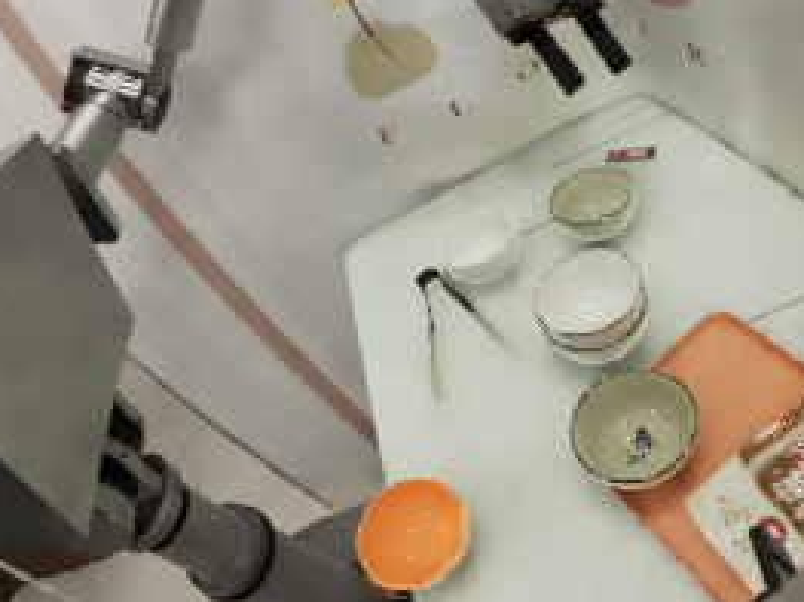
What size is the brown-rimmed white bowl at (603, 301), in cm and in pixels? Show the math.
Actual span ~ 11.4 cm
Edge pixels: (534, 297), (641, 297)
Span in the image = 641 - 534 = 107 px
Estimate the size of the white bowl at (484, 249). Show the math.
Actual span ~ 11.4 cm
Edge pixels: (440, 265), (519, 226)
Span in the image = sqrt((519 - 440)**2 + (265 - 226)**2) = 88 px
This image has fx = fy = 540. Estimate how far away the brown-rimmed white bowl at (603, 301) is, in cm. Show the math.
Depth = focal length * actual span / span in the image = 540 * 11.4 / 107 = 57.5 cm
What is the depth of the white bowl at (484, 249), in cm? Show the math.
Depth = focal length * actual span / span in the image = 540 * 11.4 / 88 = 70.0 cm
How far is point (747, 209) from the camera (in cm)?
60.2
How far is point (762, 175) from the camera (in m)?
0.625
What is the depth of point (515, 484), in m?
0.512
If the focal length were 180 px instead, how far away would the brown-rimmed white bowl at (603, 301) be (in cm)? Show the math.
Depth = focal length * actual span / span in the image = 180 * 11.4 / 107 = 19.2 cm
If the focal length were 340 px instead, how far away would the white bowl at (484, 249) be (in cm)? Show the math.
Depth = focal length * actual span / span in the image = 340 * 11.4 / 88 = 44.0 cm
